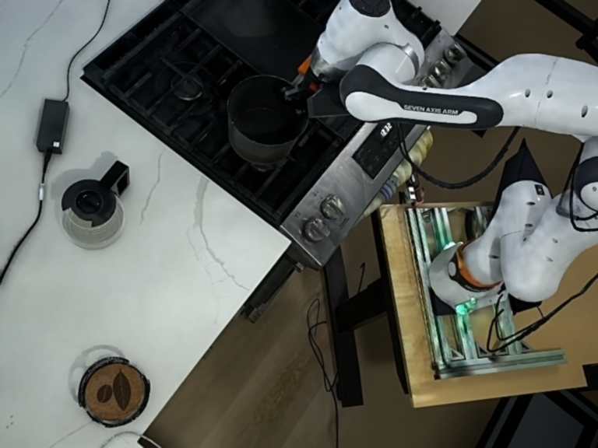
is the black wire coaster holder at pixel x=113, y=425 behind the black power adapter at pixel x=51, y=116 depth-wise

No.

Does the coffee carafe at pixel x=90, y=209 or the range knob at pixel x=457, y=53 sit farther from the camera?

The range knob.

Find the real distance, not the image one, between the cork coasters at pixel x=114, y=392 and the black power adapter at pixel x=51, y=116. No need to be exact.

2 feet.

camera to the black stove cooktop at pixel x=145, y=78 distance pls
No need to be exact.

4 feet.

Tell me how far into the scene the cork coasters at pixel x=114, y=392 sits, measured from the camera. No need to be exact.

3 feet.

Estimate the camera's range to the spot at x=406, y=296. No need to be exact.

5 feet.

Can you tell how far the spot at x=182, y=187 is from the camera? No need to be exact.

4 feet.

